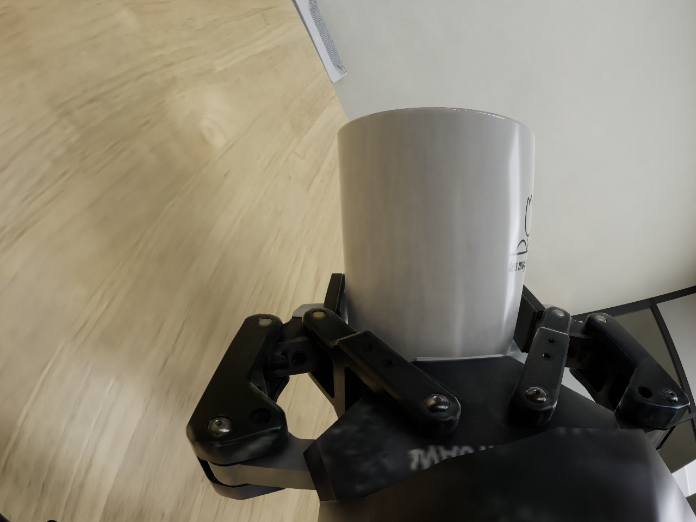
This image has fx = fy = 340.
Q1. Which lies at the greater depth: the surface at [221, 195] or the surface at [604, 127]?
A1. the surface at [604, 127]

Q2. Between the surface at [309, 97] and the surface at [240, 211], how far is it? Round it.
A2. 0.22 meters

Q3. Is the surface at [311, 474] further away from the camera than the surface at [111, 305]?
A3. no

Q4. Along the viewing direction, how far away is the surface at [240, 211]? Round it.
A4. 0.22 meters

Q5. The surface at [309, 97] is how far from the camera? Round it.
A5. 0.37 meters

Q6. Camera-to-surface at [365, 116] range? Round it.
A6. 0.11 meters

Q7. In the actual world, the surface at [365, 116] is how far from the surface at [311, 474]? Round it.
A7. 0.11 meters

